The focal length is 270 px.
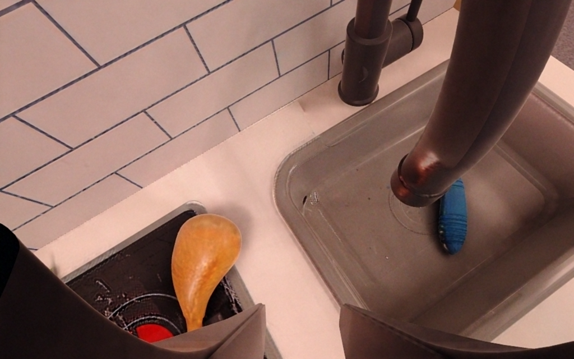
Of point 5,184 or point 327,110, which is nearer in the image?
point 5,184

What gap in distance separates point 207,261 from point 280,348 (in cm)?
7.7

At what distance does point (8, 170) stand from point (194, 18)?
0.467 feet

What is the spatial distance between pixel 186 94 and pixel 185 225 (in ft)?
0.297

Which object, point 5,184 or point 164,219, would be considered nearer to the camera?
point 5,184

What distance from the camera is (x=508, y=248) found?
0.788ft

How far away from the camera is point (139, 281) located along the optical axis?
0.674 ft

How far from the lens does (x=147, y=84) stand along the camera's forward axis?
0.165 meters

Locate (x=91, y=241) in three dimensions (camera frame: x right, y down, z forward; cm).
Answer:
(-16.4, 5.2, 22.7)

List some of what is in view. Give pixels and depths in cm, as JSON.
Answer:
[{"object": "tap lever", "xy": [415, 6], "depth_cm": 19.6}, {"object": "spoon", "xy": [456, 230], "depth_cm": 24.1}, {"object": "drumstick", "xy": [206, 249], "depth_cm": 17.5}]

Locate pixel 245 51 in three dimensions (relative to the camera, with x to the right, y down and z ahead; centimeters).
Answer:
(-2.8, -8.7, 18.4)

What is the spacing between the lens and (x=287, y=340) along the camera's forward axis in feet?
0.602

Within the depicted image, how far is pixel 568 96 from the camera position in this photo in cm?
22.6

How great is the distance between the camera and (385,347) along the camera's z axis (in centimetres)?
6.0

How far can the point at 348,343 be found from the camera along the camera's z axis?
0.299 feet

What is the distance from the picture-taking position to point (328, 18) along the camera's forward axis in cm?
20.0

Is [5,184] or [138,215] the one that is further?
[138,215]

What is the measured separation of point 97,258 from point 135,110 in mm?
127
